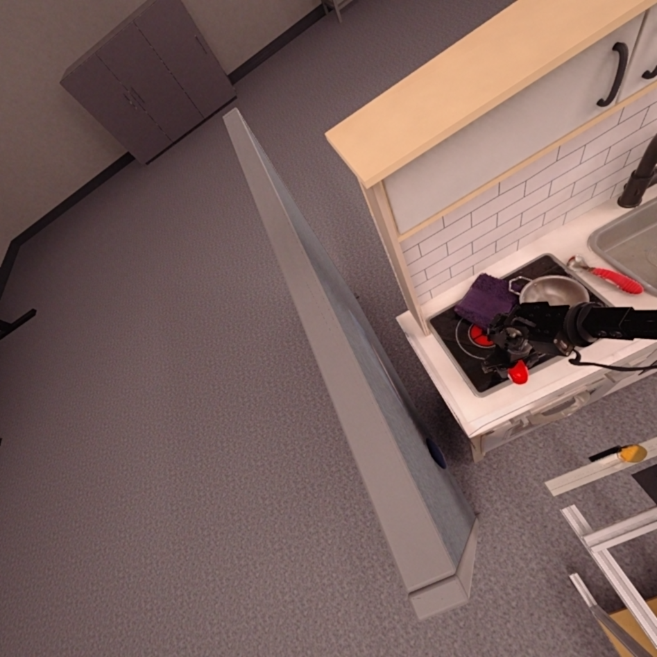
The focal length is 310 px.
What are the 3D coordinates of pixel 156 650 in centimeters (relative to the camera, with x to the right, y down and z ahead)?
(-66.6, 124.6, 121.6)

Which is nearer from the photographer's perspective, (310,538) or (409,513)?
(409,513)

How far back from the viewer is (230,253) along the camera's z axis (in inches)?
85.50

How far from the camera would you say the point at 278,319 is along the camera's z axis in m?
1.723

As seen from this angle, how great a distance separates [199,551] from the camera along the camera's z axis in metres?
1.323

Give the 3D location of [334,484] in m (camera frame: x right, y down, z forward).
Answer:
(0.024, 0.607, 1.223)

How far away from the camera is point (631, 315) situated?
287 millimetres

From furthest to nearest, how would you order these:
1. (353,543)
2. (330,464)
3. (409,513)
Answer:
1. (330,464)
2. (353,543)
3. (409,513)

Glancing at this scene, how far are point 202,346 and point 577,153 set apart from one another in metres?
1.828

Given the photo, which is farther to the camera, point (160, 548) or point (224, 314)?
point (224, 314)

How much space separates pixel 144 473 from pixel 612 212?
206.1 cm

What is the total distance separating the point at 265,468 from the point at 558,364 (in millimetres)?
1194

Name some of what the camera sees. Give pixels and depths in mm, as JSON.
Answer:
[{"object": "spoon", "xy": [634, 289], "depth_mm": 537}]

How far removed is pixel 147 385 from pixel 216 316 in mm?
587

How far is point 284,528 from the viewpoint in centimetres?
122.6

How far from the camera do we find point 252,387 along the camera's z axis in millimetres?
1589

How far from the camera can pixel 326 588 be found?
42.65 inches

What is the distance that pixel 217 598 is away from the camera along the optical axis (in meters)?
1.211
